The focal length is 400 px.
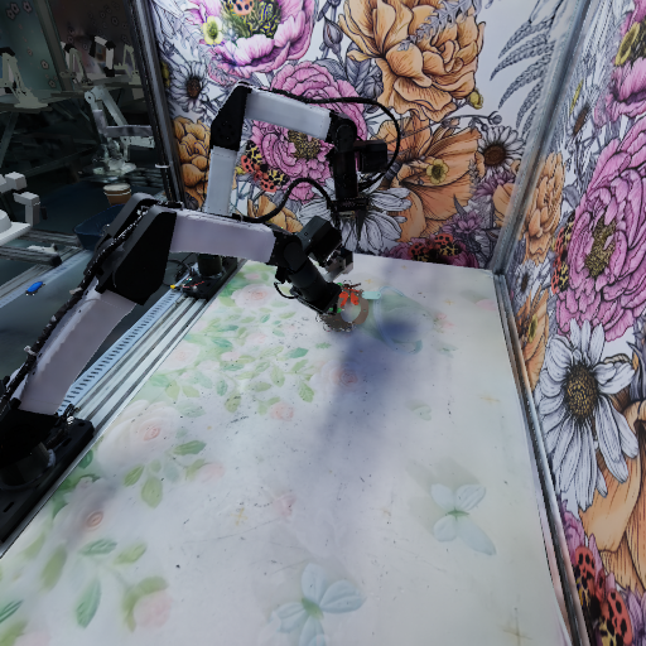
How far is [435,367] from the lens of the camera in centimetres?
82.9

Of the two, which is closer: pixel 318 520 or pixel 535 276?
pixel 318 520

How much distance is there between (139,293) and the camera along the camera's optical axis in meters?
0.540

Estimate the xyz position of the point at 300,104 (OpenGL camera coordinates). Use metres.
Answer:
(-0.047, 0.461, -0.849)

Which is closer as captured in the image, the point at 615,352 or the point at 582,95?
the point at 615,352

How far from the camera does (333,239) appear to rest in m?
0.754

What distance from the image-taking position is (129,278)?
0.521 metres

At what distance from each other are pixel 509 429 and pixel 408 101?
809 millimetres

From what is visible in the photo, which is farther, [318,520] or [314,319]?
[314,319]

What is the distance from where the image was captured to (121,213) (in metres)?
0.555

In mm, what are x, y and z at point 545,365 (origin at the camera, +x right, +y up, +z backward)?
(425, -81, -768)

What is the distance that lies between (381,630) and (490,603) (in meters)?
0.140

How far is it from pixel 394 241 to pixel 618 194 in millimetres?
680

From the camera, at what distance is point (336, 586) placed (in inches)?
19.96

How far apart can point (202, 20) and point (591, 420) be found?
3.986 ft

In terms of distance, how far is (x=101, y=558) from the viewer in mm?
530

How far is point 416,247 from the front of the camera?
123.1 centimetres
